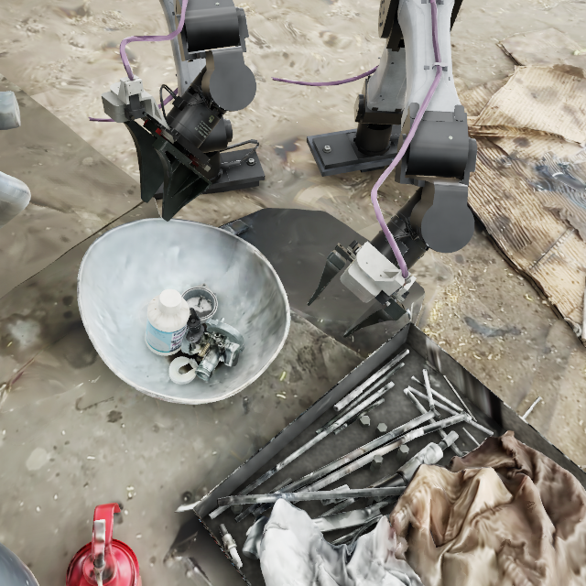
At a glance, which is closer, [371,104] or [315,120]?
[371,104]

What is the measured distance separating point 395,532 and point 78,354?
49.3 cm

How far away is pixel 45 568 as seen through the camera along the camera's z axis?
0.806 meters

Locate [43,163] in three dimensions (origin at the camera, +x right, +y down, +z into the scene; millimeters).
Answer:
(-426, -221, 1185)

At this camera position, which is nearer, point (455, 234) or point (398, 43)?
point (455, 234)

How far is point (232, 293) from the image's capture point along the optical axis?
1.029 metres

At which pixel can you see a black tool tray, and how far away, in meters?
(499,418), 0.937 meters

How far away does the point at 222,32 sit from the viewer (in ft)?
2.827

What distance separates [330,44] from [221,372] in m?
0.903

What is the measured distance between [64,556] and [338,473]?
0.341m

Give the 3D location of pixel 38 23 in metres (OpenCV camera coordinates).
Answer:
(-0.547, -0.581, 1.493)

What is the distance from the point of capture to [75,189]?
115.4cm

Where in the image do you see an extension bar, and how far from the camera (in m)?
(351, 395), 0.948 m

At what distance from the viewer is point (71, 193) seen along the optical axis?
1148 millimetres

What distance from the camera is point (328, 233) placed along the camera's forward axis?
46.03 inches

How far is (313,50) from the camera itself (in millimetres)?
1531

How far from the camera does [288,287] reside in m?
1.100

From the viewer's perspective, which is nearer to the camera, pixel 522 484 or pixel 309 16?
pixel 522 484

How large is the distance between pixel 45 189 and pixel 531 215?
0.855 meters
